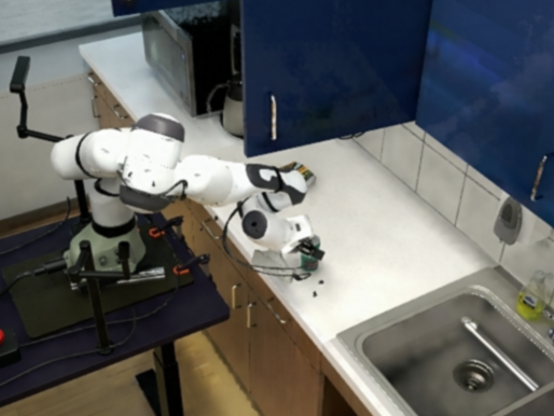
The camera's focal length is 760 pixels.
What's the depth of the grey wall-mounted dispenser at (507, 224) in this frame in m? 2.00 m.
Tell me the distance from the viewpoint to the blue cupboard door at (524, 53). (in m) 1.42 m.
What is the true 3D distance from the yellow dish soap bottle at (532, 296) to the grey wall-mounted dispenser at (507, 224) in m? 0.21 m.
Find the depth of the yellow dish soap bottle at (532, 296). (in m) 2.02 m.
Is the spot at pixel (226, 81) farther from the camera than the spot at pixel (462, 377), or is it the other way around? The spot at pixel (226, 81).
